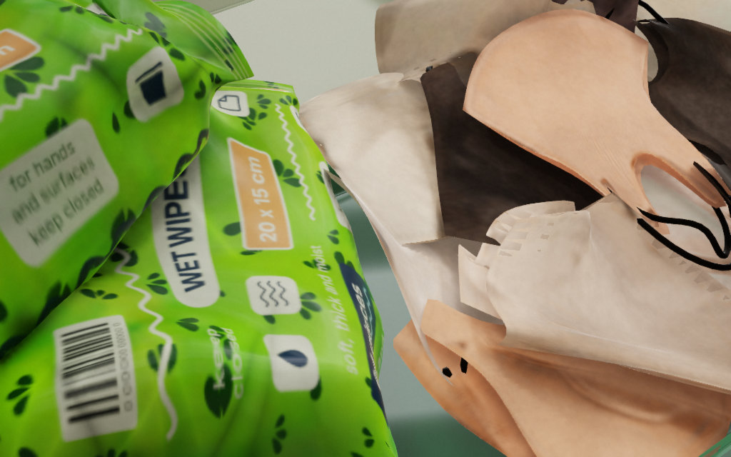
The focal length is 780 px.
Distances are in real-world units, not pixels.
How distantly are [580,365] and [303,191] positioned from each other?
0.11 metres

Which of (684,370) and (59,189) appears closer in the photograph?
(59,189)

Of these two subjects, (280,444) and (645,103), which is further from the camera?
(645,103)

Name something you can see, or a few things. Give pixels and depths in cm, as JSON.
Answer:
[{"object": "white mask", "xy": [562, 279], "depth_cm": 27.4}, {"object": "peach mask", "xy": [574, 121], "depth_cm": 32.8}]

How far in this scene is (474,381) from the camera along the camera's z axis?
0.26 m

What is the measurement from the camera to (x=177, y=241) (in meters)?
0.24

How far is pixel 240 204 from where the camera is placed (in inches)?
9.88

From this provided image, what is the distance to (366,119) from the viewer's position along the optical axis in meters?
0.33

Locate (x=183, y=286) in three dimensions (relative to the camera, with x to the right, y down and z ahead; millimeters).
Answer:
(-52, 17, 223)

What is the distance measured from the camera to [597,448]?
0.25 m

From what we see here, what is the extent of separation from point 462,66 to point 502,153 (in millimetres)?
59

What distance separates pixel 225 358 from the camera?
197 millimetres

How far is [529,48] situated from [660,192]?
8.6 cm

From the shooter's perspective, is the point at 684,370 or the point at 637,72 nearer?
the point at 684,370

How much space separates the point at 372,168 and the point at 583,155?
0.09 m

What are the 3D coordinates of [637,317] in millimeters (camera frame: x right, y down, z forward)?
(100, 33, 286)

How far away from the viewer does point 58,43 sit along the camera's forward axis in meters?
0.20

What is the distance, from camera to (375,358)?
247mm
